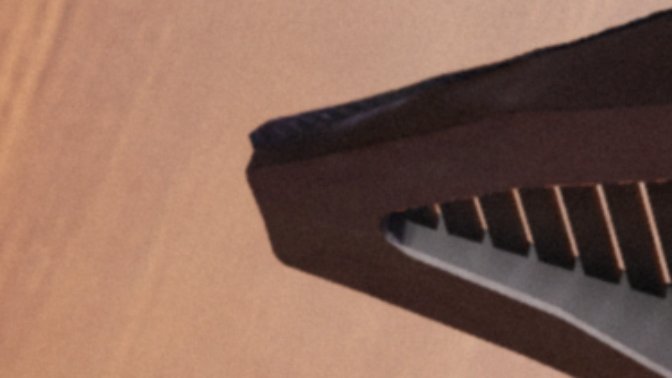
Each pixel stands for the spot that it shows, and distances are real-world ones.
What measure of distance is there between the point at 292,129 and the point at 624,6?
0.849 ft

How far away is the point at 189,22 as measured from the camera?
2.182ft

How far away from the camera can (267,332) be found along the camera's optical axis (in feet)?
2.064

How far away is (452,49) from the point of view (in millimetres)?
660

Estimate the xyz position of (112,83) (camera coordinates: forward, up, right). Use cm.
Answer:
(65.8, 1.7, -3.7)

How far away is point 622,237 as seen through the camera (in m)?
0.406

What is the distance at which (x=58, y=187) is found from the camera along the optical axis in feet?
2.121

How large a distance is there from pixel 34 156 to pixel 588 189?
0.259m

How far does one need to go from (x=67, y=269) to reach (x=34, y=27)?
0.161 ft

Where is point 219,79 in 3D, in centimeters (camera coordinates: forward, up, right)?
(65.8, 1.8, -1.9)

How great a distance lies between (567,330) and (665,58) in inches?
1.58

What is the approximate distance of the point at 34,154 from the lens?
2.134ft

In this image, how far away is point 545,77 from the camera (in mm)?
390

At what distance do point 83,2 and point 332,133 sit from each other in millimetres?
266

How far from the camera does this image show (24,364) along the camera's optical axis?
627mm

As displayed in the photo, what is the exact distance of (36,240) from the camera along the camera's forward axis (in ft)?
2.102

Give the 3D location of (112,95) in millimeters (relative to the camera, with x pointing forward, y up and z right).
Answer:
(657, 15, -36)

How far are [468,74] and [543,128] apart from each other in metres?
0.016
